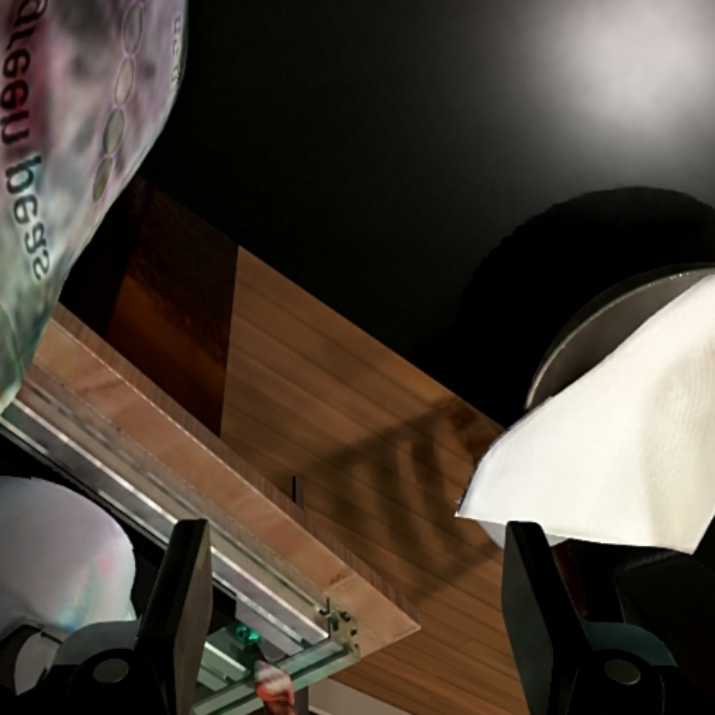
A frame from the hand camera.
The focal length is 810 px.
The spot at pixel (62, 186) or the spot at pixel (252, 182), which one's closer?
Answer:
spot at pixel (62, 186)
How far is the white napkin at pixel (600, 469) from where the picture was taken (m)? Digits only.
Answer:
0.463
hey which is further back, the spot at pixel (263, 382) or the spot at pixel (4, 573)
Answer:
spot at pixel (263, 382)
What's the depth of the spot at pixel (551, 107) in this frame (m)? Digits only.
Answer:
0.396
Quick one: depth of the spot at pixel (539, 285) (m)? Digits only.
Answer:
0.458
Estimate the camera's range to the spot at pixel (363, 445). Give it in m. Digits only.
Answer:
1.555
